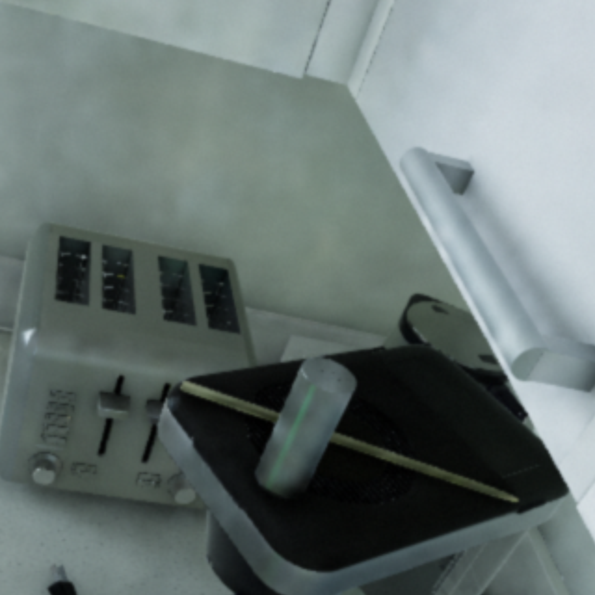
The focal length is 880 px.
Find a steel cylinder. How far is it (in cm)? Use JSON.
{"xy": [315, 393], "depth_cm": 47.1}
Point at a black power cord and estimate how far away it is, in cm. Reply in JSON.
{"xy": [67, 592], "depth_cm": 82.9}
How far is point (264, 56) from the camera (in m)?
0.65
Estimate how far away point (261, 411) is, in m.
0.57
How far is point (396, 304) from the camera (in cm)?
116.8
